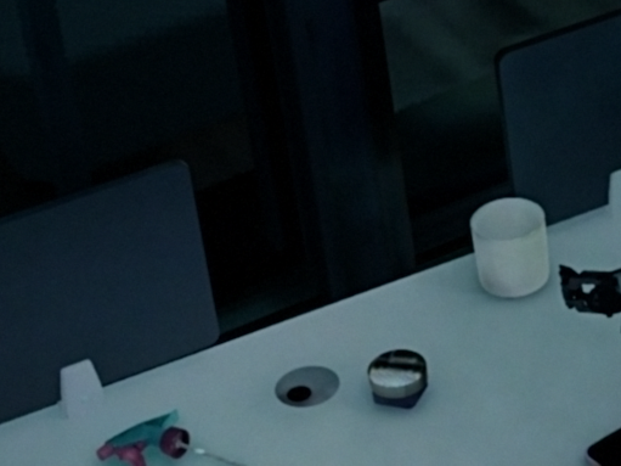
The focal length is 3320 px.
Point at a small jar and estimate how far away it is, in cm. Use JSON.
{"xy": [389, 387], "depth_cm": 341.4}
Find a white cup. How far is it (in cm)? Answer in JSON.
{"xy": [504, 222], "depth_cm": 362.8}
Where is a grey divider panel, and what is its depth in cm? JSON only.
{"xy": [45, 276], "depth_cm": 339.5}
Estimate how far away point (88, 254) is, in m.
3.41
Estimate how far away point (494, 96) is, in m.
4.24
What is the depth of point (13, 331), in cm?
340.5
